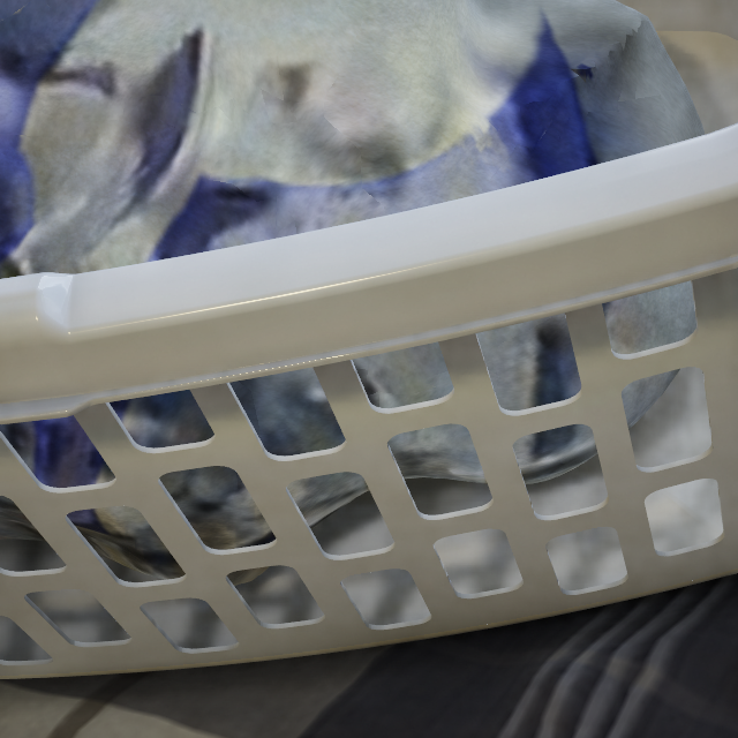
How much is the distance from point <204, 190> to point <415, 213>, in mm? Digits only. 181
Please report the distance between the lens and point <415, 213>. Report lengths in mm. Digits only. 501
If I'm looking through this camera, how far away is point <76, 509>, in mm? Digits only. 613
